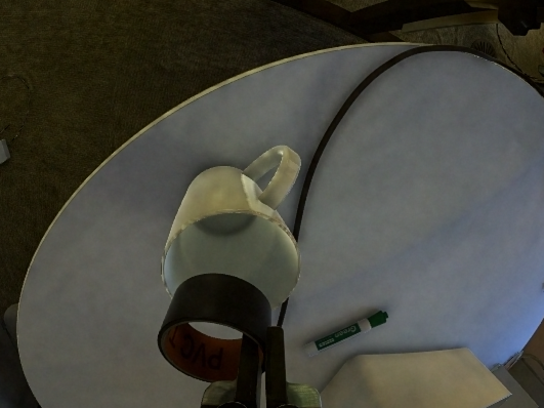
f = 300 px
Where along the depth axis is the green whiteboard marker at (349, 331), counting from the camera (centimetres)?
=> Approximately 35.2 centimetres
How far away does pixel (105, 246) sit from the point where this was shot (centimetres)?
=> Approximately 25.3 centimetres
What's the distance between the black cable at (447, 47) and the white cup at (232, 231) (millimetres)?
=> Approximately 264 millimetres
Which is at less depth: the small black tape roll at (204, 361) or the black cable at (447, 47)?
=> The small black tape roll
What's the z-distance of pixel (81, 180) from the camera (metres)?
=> Approximately 0.895 metres
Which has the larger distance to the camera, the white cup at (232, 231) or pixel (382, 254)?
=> Pixel (382, 254)
